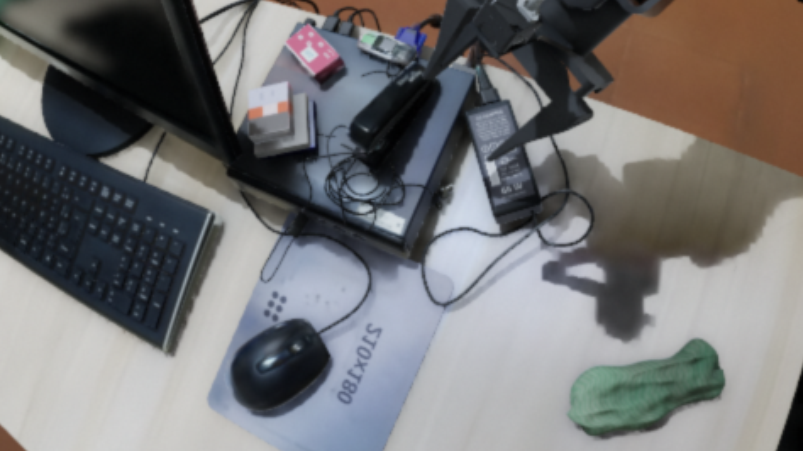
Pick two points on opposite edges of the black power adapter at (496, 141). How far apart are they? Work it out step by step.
Actual size: about 14.1 cm
Endpoints: (477, 80), (520, 218)
Size in pixels = sqrt((520 - 477)^2 + (218 - 80)^2) = 145 px
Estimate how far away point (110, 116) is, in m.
0.624
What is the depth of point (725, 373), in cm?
48.9
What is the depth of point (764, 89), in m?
1.345
